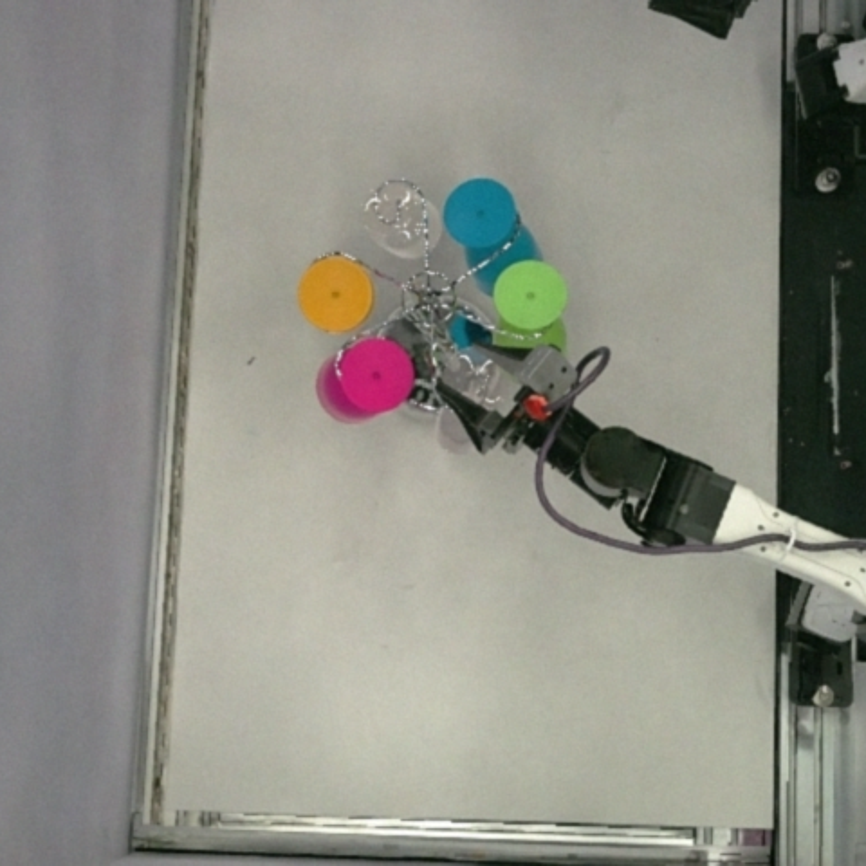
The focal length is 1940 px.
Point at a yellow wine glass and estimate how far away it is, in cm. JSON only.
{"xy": [323, 285], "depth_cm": 198.4}
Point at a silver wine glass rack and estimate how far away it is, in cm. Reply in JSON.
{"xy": [433, 347], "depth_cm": 199.7}
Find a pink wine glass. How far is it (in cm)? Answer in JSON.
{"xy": [361, 392], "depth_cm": 197.0}
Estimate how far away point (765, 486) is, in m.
2.303
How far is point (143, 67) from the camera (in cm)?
214.2
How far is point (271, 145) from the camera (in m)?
2.367
